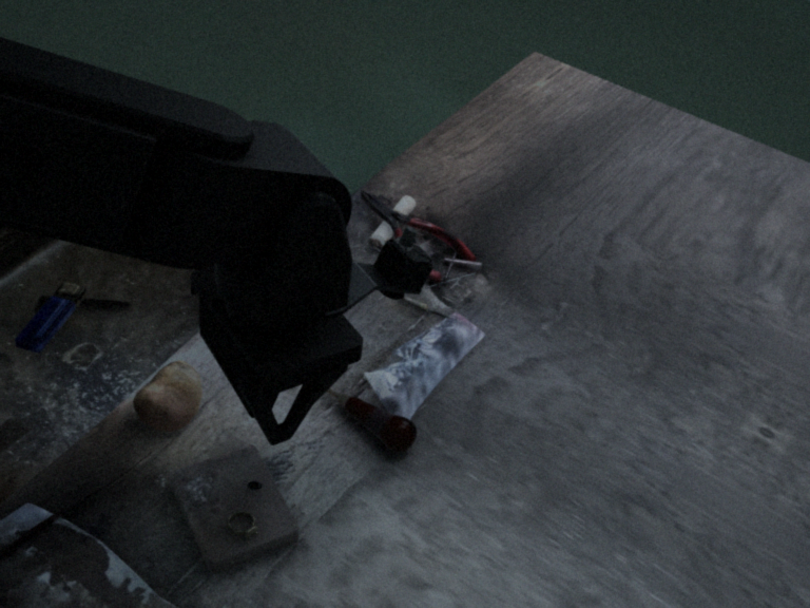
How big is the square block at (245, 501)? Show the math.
Real size ≈ 6.1 cm
Edge pixels: (190, 527), (277, 487)
Apparent size = √((277 - 190)² + (527 - 487)²) = 96 px
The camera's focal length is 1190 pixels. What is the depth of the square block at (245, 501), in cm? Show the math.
Depth = focal length × real size / apparent size = 1190 × 6.1 / 96 = 75.6 cm
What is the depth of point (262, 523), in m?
0.748
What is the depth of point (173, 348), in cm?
101.2
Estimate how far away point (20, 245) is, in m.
1.073
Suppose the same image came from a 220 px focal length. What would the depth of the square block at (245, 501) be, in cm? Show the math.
Depth = focal length × real size / apparent size = 220 × 6.1 / 96 = 14.0 cm
